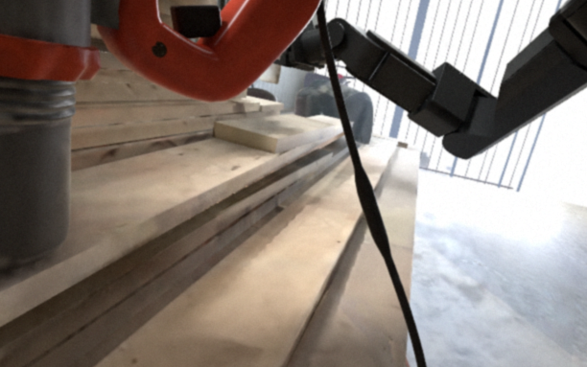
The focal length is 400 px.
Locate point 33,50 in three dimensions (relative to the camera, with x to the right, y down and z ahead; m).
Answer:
(-0.102, -0.052, 0.181)

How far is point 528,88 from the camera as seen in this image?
56.9cm

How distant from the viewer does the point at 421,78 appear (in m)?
0.72

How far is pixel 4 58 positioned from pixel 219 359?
0.19 meters

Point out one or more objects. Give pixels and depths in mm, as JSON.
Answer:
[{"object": "wooden plank", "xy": [256, 132], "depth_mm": 596}, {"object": "black cord", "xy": [361, 174], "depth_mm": 302}]

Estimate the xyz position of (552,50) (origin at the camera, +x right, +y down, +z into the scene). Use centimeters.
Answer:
(34.4, -17.5, 51.1)

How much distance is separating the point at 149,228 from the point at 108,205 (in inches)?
1.46

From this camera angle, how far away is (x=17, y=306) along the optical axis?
209 millimetres

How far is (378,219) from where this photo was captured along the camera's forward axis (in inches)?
11.69

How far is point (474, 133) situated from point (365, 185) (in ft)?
1.71

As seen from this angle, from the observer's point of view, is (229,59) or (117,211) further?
(117,211)

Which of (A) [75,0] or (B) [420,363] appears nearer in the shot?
(A) [75,0]

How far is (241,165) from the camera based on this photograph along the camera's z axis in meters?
0.49

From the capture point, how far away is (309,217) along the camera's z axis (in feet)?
1.83

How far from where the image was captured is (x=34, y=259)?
220 millimetres

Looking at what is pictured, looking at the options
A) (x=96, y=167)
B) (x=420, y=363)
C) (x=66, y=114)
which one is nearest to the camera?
(x=66, y=114)

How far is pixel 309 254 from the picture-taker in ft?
1.42

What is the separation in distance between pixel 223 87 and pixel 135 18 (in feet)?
0.21
